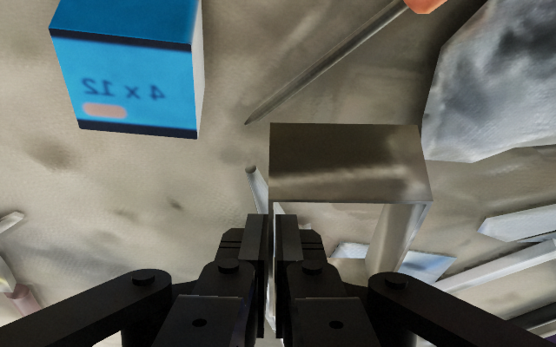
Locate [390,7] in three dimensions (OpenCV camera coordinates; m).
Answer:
(0.041, -0.060, 0.173)

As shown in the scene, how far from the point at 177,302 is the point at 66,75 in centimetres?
12.2

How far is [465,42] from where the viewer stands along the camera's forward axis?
184 mm

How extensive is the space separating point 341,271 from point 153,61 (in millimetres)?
109

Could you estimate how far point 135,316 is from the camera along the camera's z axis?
0.097 m

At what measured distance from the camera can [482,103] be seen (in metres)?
0.206

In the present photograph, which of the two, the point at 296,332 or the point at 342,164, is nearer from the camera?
the point at 296,332

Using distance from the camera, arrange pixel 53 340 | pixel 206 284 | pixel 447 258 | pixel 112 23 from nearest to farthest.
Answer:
1. pixel 53 340
2. pixel 206 284
3. pixel 112 23
4. pixel 447 258

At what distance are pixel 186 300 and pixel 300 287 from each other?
2.7 centimetres

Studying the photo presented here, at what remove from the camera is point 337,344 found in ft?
0.248

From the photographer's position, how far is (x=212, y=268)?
0.366ft

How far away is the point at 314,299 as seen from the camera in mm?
89

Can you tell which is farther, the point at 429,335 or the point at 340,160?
the point at 340,160

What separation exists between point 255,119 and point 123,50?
0.229 feet

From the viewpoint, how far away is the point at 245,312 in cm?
9.5

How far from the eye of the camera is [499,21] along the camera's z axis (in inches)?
6.86

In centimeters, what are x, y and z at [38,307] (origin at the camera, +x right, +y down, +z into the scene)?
(-21.5, 12.0, 43.2)
